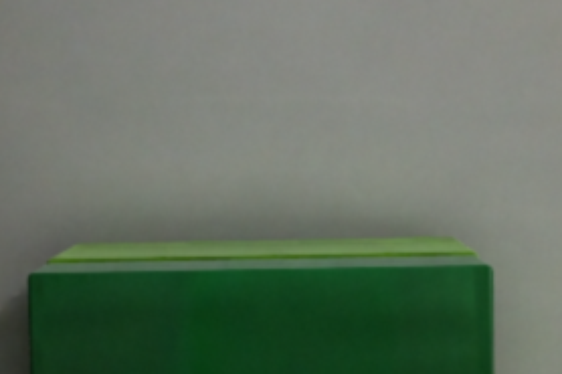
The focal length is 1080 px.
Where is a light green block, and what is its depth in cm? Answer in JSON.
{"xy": [449, 245], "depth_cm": 15.5}
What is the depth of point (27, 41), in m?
0.167
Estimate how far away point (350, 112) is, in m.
0.167
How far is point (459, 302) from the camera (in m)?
0.137
